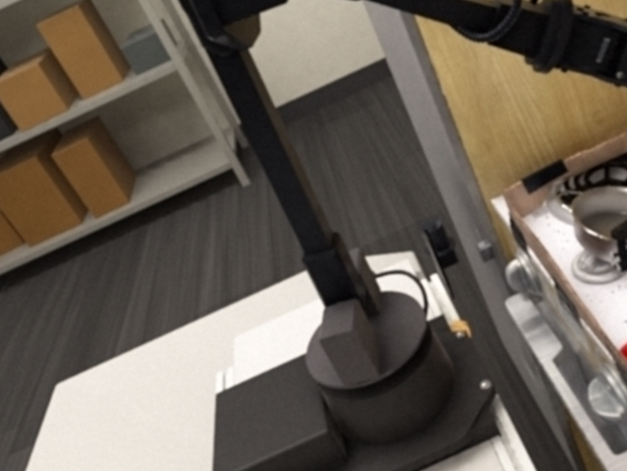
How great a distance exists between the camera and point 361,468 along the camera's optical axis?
1.726 feet

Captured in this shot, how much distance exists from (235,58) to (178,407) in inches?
17.89

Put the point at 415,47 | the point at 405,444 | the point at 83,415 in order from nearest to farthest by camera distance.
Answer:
the point at 405,444
the point at 415,47
the point at 83,415

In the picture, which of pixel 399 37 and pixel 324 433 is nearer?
pixel 324 433

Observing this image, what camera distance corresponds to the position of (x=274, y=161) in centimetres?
45.4

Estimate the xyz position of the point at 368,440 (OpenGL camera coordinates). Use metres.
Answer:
(0.043, -0.156, -0.536)

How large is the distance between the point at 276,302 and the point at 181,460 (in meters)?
0.216

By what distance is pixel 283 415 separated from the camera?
55.5 centimetres

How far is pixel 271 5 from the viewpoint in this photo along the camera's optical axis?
0.355 m

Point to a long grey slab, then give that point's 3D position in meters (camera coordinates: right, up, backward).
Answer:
(422, 110), at (0.142, 0.164, -0.856)

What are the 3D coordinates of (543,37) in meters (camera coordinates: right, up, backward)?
(0.136, 0.117, -0.380)

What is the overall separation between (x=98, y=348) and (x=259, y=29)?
1.811 metres

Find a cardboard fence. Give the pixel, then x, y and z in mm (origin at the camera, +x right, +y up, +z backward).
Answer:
(582, 159), at (289, 82, -701)

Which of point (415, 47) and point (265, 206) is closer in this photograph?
point (415, 47)

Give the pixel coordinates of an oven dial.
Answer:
(609,403)

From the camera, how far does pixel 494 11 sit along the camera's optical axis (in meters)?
0.382

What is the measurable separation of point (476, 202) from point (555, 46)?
0.410 m

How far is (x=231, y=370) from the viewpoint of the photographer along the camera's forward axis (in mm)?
727

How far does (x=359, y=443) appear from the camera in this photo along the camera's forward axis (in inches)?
21.50

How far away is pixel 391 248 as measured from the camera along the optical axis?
5.979ft
